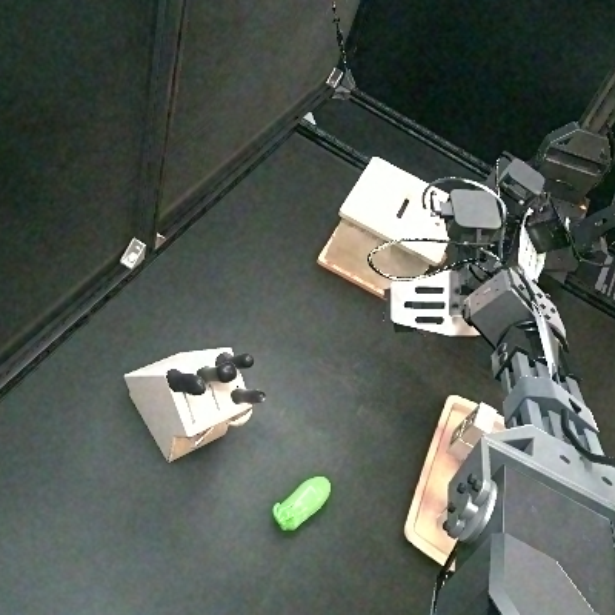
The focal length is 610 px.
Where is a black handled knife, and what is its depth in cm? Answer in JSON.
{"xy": [222, 371], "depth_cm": 53.3}
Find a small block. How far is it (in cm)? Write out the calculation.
Position in the image: (474, 425)
Edges: (469, 444), (488, 406)
Apparent size = √((488 − 469)² + (444 − 406)²) = 42 px
Physical size ≈ 5.0 cm
Depth = focal length × physical size ÷ apparent size = 610 × 5.0 ÷ 42 = 72.6 cm
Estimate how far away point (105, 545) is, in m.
0.585
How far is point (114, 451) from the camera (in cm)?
64.2
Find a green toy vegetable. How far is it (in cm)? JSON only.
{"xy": [285, 515], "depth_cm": 62.3}
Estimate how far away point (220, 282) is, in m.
0.819
